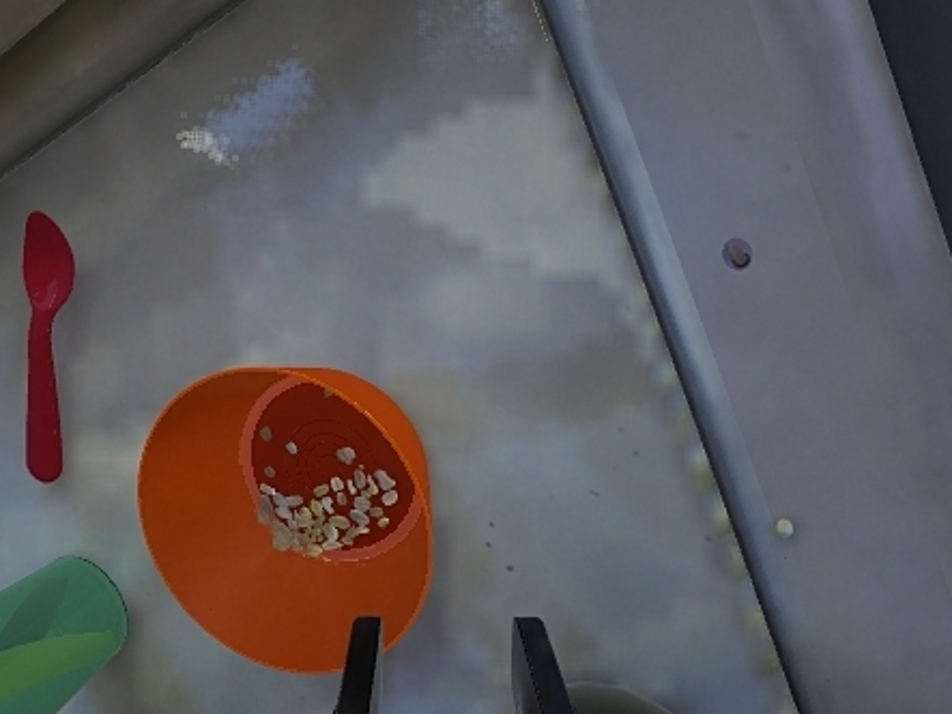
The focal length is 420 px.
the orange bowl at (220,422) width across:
4.7 inches
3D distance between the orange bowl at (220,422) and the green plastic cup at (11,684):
6.0 inches
